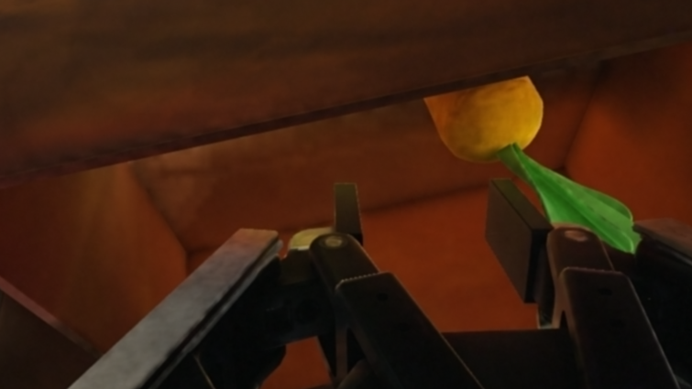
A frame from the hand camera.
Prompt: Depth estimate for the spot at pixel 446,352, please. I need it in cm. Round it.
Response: 8 cm.

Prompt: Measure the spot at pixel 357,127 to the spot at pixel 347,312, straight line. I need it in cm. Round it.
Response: 22 cm.

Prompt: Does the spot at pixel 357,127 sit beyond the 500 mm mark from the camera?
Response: Nope.

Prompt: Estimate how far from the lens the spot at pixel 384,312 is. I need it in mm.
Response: 90 mm.

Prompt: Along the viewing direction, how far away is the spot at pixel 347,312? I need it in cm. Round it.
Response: 10 cm.

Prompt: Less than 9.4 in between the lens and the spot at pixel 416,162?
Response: Nope.

